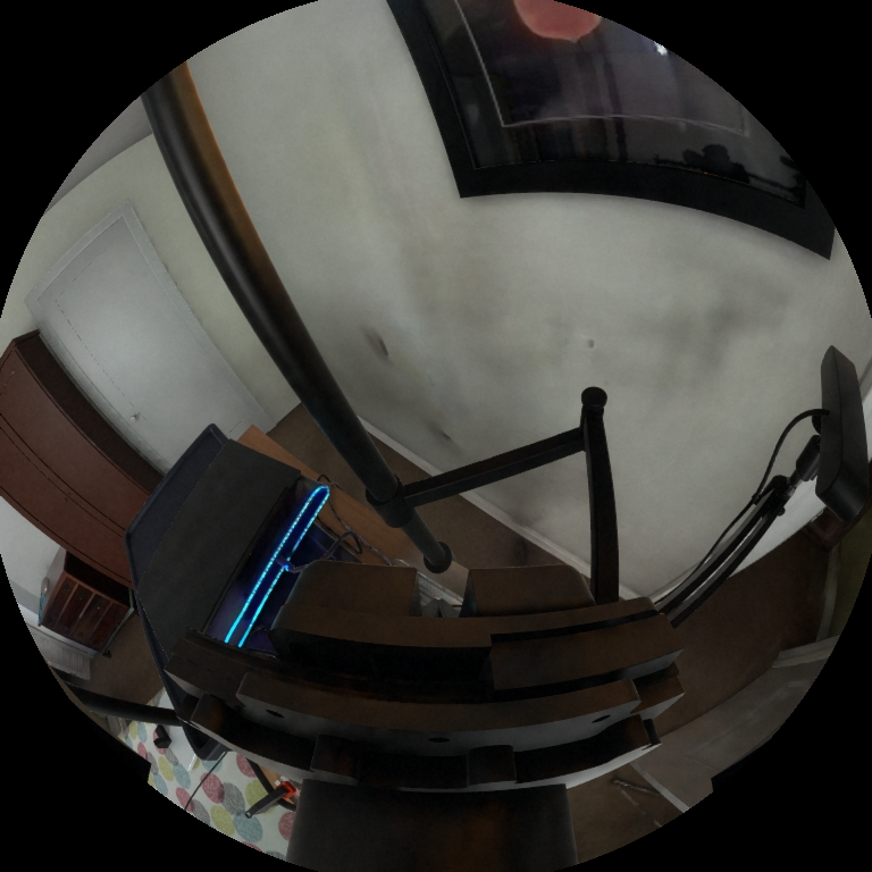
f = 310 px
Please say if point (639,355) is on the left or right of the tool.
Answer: right
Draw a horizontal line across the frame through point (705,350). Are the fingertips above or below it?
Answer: below
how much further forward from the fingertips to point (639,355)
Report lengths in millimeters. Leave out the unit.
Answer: 304
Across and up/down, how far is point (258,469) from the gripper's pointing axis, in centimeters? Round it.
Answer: left 27; down 6
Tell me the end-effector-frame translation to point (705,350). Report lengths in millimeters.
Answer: right 354; up 139; forward 215
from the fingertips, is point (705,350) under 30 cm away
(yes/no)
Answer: no
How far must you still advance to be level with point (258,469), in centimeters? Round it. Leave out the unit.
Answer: 26
